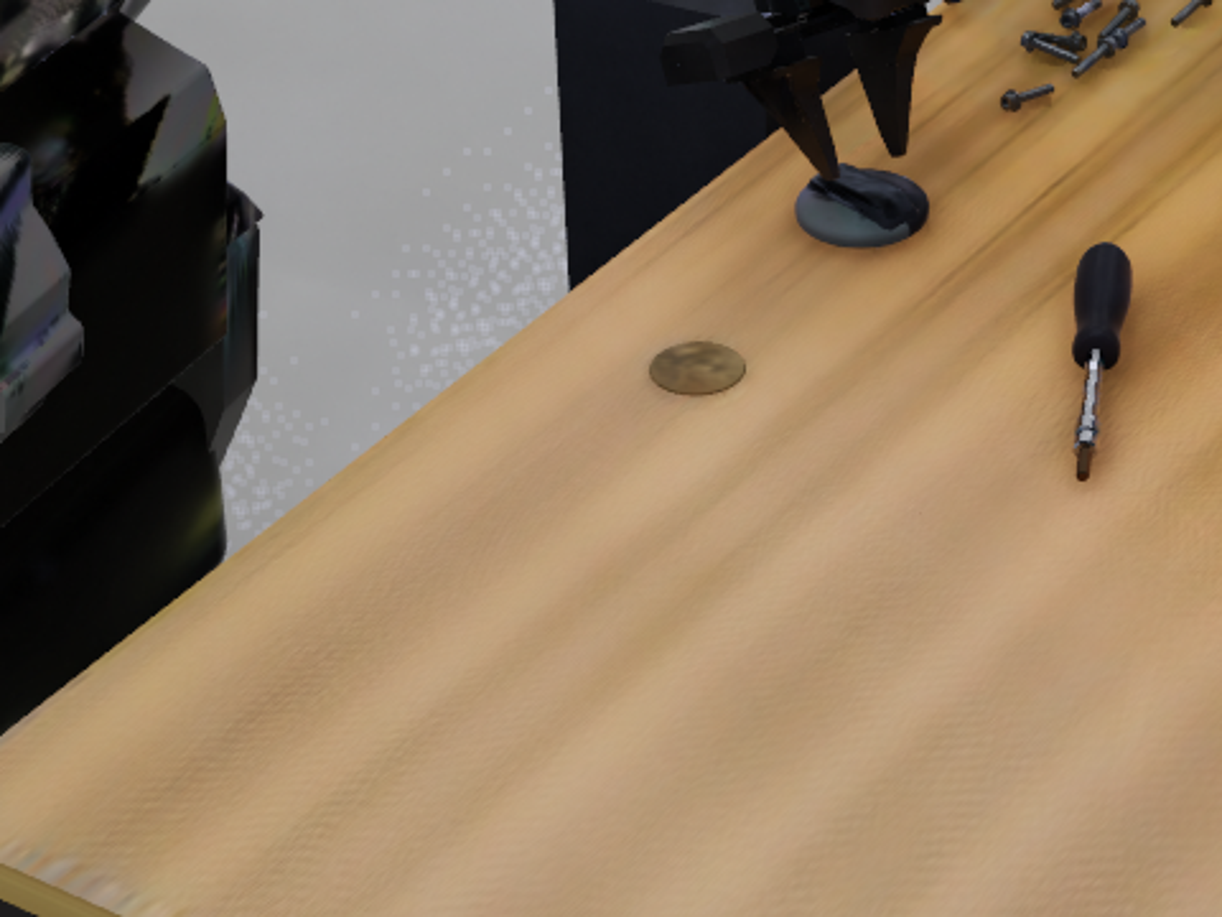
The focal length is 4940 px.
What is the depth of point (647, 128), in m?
2.974
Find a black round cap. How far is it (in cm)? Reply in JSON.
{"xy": [882, 220], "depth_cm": 267.9}
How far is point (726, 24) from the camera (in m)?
2.615
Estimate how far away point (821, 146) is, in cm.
266.4
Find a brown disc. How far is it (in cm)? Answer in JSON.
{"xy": [688, 378], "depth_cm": 257.7}
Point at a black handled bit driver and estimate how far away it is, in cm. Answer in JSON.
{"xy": [1103, 263], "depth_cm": 261.1}
